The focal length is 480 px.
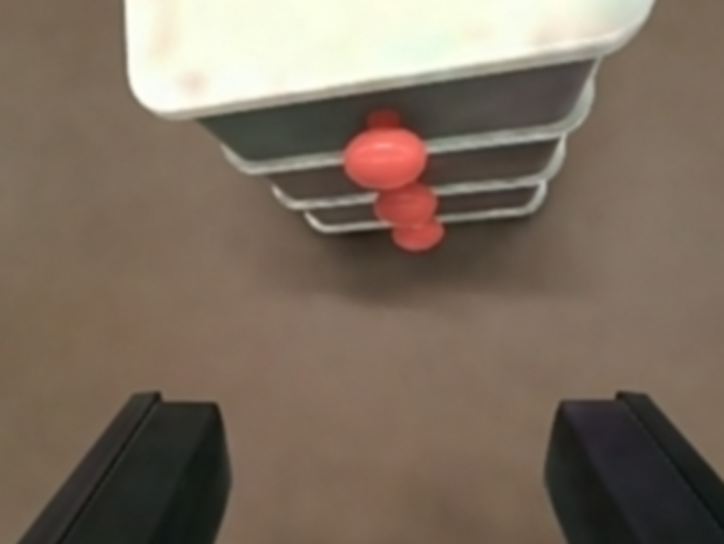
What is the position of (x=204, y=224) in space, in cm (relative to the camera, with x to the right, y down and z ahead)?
(-9.8, -2.4, 31.2)

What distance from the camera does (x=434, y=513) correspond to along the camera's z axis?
0.253m

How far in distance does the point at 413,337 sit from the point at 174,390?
6.13 inches

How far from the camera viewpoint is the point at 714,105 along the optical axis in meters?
0.258

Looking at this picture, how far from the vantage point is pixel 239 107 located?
0.468ft

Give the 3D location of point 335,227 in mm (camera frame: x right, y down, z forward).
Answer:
(-14, -21, 284)

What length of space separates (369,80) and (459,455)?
0.202 meters

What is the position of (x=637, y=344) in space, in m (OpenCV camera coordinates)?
(0.145, 0.041, 0.246)

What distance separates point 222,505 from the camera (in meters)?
0.072

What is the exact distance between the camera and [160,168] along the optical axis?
324mm

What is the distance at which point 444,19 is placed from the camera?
0.130 m

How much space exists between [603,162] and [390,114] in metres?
0.163

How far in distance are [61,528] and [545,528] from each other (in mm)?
256

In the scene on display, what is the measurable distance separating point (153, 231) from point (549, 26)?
0.265 meters

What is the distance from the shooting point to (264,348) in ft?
0.953

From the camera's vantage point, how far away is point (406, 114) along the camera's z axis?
15.7 cm

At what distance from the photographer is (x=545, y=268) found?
26.3cm
